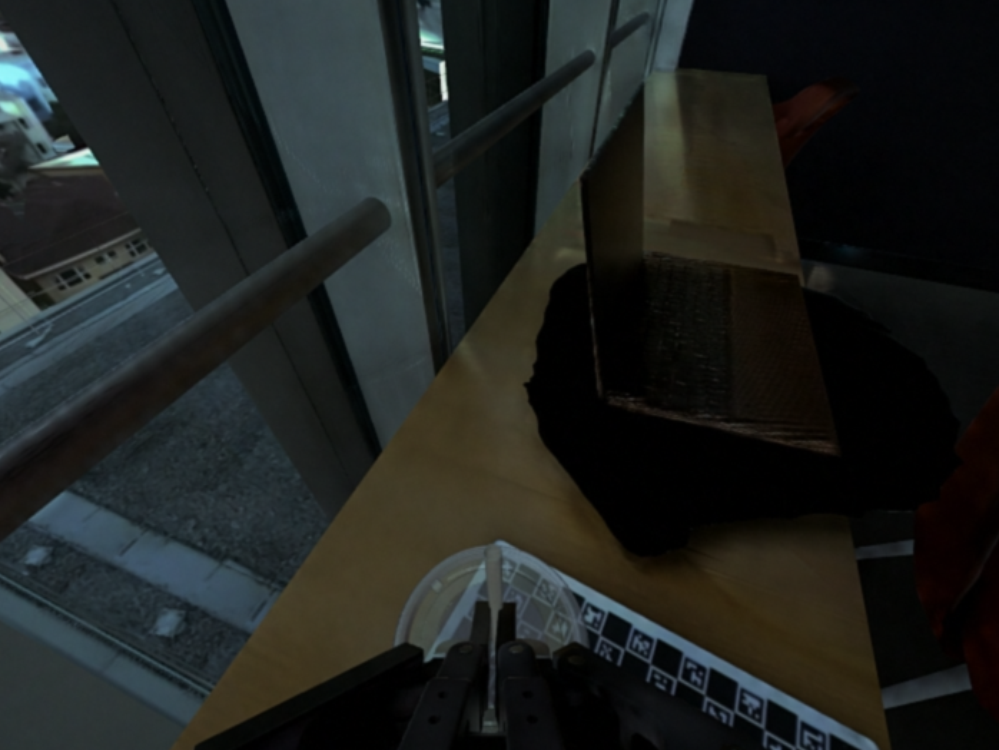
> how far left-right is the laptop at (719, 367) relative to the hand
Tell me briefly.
Probably 24.2 cm right.
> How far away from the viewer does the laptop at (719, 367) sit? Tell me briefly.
Looks like 46.9 cm.
